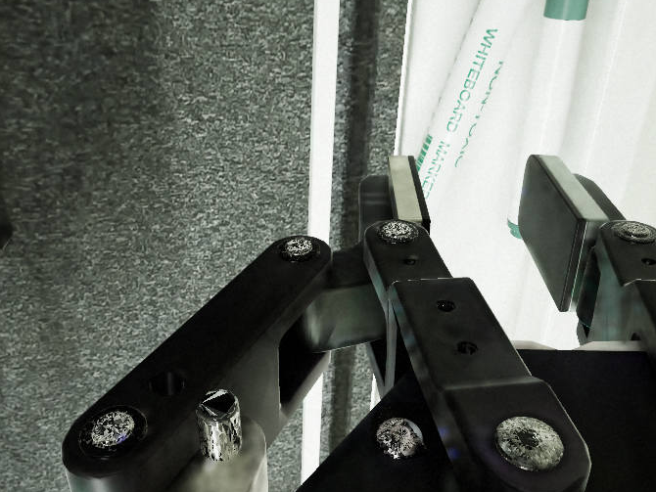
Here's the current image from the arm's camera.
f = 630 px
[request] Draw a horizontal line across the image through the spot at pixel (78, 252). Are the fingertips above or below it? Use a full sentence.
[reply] In the image, the fingertips are above the spot at pixel (78, 252).
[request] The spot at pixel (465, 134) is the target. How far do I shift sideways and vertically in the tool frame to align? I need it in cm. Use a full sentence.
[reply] To line the gripper up with the spot at pixel (465, 134) in its own frame, it should move 1.7 cm right and 1.6 cm down.
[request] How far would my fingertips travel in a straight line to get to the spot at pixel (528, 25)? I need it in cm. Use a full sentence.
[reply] Distance from the claw tips to the spot at pixel (528, 25) is estimated at 12.2 cm.
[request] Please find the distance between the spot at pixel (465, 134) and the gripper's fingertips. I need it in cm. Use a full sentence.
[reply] Distance from the claw tips to the spot at pixel (465, 134) is estimated at 8.9 cm.
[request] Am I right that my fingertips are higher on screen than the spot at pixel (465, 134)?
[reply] No.
